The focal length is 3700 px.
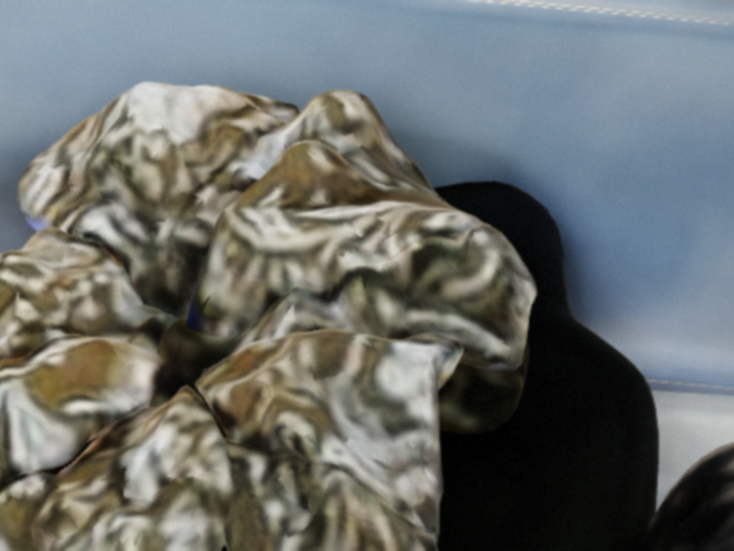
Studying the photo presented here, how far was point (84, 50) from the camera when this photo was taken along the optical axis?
62.0 cm

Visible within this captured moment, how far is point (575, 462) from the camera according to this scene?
57.1cm

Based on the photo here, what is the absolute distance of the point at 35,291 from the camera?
0.559 meters

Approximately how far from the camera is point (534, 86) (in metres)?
0.614

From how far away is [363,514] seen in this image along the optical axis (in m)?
0.523

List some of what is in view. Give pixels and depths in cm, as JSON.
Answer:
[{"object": "patterned scrunchie", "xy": [258, 277], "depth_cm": 55.1}]

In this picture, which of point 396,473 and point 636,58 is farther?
point 636,58

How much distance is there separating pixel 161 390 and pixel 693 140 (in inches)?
4.44

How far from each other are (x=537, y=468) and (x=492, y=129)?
71 mm

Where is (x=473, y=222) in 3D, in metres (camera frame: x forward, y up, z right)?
(0.543, 0.008, 0.016)

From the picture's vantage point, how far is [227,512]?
532 mm

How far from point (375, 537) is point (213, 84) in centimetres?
12.0

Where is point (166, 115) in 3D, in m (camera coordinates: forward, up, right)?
(0.568, 0.025, -0.031)

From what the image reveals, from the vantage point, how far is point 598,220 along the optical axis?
622 mm

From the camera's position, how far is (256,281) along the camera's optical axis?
0.552 meters

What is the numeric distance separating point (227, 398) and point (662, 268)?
0.114 m

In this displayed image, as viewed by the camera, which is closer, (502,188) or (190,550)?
(190,550)
